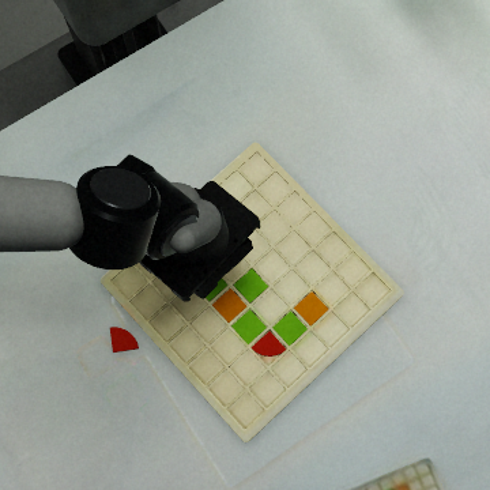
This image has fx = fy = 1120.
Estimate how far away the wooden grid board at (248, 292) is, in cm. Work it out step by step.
Physical size ≈ 21.8 cm
Opposite edges: (172, 361), (332, 218)
Size in the image = √((332 - 172)² + (361 - 218)²) = 215 px
Distance from the camera = focal length · physical size / size in the image = 1120 · 21.8 / 215 = 113.6 cm
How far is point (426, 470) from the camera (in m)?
1.11
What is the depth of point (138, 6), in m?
1.17
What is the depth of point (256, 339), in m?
1.13
